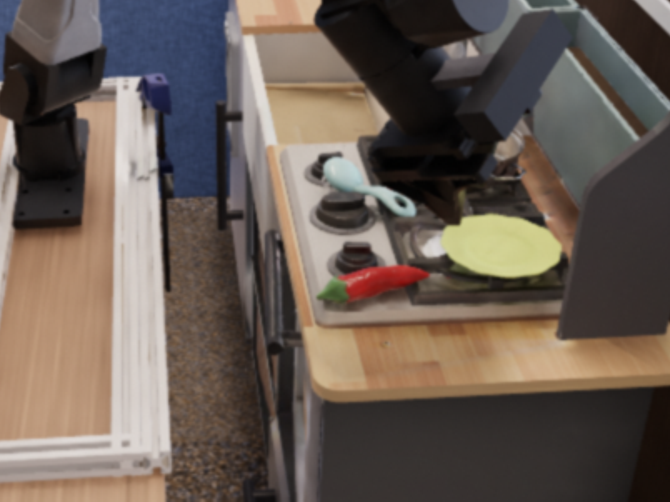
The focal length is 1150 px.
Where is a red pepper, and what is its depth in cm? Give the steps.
Location: (369, 284)
Endpoints: (317, 296), (419, 268)
Size in the image = sqrt((419 - 317)^2 + (296 - 268)^2) = 106 px
Real size: about 8.6 cm
Distance = focal length * real size / size in the image = 1150 * 8.6 / 106 = 93.3 cm
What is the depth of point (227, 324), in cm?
179.1
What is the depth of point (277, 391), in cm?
132.6
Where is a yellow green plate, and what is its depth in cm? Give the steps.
Location: (530, 244)
Endpoints: (442, 236), (559, 256)
Size in the image = sqrt((559 - 442)^2 + (256 - 236)^2) = 119 px
Real size: about 9.5 cm
Distance = focal length * real size / size in the image = 1150 * 9.5 / 119 = 91.8 cm
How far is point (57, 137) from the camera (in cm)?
106.7
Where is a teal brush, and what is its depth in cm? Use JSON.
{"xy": [335, 172], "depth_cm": 103.5}
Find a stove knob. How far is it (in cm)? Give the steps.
Location: (354, 214)
Endpoints: (316, 210), (368, 210)
Size in the image = 368 - 316 = 52 px
Real size: about 4.6 cm
Distance = focal length * real size / size in the image = 1150 * 4.6 / 52 = 101.7 cm
